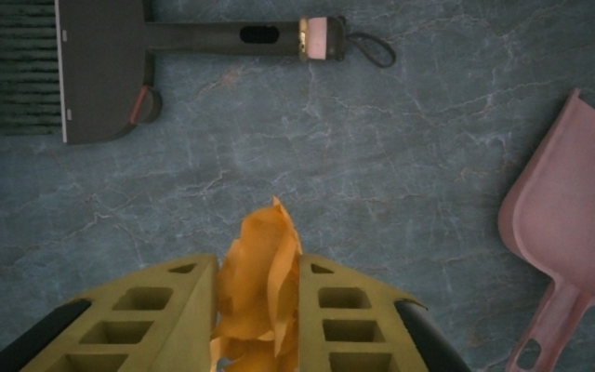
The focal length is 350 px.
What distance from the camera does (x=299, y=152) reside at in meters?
0.273

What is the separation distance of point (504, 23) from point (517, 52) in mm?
23

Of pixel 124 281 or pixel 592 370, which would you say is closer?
pixel 124 281

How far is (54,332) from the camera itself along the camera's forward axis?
0.062 meters

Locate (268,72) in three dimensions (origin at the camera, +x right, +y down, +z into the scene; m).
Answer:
(-0.022, -0.086, 0.266)

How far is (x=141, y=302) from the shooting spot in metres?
0.082

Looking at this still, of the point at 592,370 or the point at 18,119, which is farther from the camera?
the point at 592,370

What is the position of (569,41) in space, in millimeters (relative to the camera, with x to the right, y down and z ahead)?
(201, -107, 261)

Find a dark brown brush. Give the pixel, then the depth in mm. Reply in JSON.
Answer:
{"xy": [90, 46], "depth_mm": 249}

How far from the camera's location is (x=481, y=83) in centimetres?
26.5

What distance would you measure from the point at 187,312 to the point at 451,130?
0.250 m

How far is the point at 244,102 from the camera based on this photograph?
269 mm

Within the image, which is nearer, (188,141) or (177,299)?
(177,299)

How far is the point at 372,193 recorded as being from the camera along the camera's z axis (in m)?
0.276

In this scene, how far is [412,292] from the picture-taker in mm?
284

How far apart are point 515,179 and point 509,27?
113 millimetres

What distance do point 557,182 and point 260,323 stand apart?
27.1cm

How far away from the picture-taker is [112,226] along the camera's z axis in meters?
0.281
